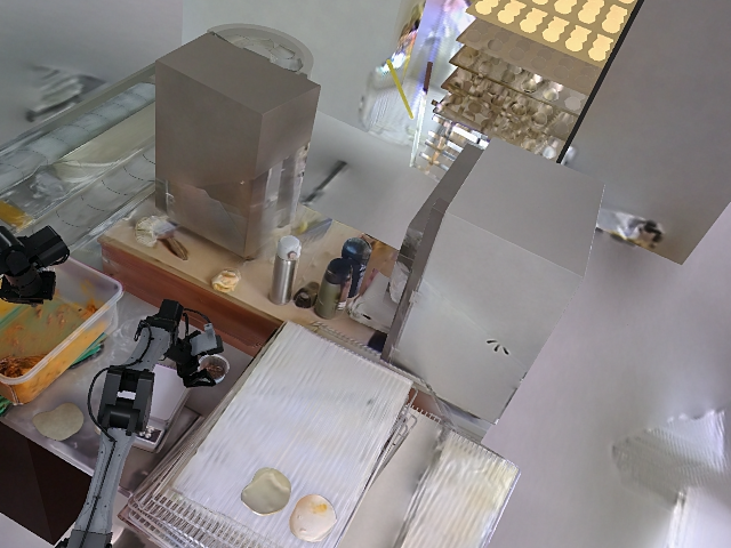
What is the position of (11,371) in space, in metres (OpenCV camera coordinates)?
(-0.821, 0.227, 1.553)

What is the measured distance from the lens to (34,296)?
1.428 metres

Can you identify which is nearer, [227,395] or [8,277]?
[8,277]

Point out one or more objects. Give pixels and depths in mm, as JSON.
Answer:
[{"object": "white rectangular sheet", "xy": [354, 407], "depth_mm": 1690}, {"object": "green flask", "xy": [339, 270], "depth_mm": 1834}, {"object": "wire tray", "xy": [232, 526], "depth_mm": 1431}, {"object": "pale round disc", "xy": [263, 494], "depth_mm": 1469}]

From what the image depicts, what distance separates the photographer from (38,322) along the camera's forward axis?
1774 millimetres

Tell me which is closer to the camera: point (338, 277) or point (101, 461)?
point (101, 461)

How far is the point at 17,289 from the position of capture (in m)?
1.380

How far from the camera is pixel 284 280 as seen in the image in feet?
6.165

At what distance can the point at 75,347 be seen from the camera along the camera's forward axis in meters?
1.684

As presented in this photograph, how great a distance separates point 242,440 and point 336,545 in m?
0.322

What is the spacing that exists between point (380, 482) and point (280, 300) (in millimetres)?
583

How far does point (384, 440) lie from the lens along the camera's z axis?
1.639 m

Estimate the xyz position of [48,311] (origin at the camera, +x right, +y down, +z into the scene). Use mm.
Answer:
(-857, 100, 1807)

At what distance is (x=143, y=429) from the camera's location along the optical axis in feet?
4.500

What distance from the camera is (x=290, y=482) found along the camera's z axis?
1510mm

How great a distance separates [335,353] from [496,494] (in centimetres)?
56.9

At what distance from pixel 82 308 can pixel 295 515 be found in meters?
0.849

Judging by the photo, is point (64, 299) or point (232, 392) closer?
point (232, 392)
